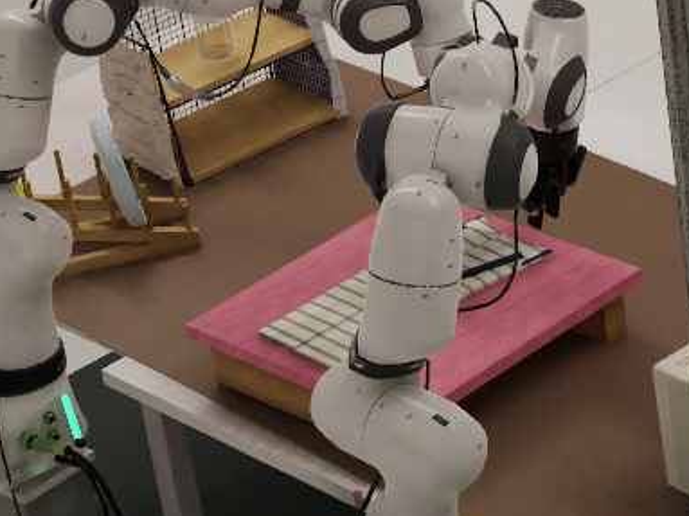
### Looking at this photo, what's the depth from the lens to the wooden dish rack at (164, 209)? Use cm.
497

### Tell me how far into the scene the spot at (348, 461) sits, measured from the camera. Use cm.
431

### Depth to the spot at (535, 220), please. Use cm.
447

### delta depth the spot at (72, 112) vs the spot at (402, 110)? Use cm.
148

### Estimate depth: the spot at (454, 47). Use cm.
418

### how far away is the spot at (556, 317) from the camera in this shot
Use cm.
437

